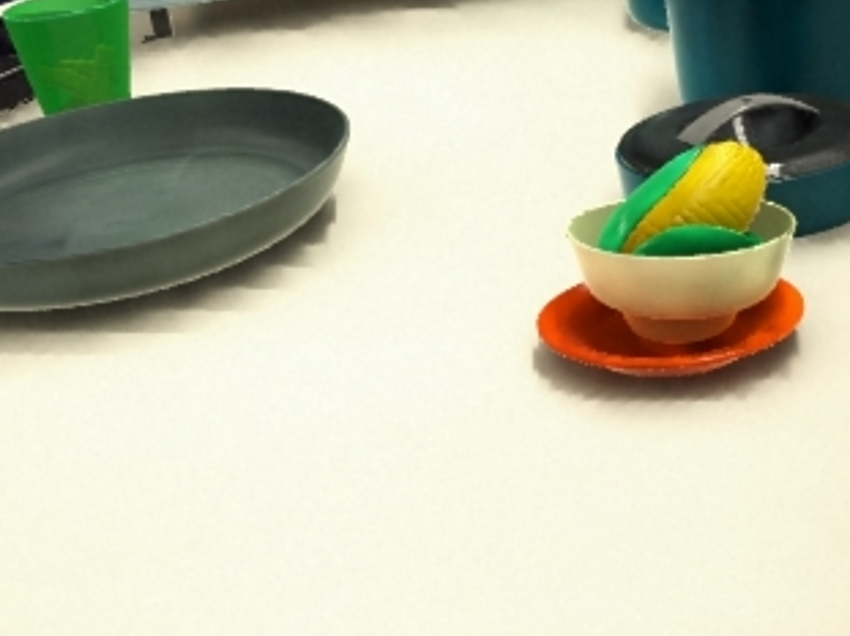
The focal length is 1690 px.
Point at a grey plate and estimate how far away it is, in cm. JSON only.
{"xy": [266, 148], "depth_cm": 91.0}
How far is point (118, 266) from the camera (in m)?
0.732
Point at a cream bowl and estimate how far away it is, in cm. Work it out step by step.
Location: (681, 304)
Endpoints: (579, 271), (780, 271)
Size in the image = 780 - 579 = 201 px
Real size ≈ 7.0 cm
Distance = focal length · real size / size in the image = 1690 · 7.0 / 201 = 58.9 cm
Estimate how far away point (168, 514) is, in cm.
57.9
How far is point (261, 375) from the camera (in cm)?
67.0
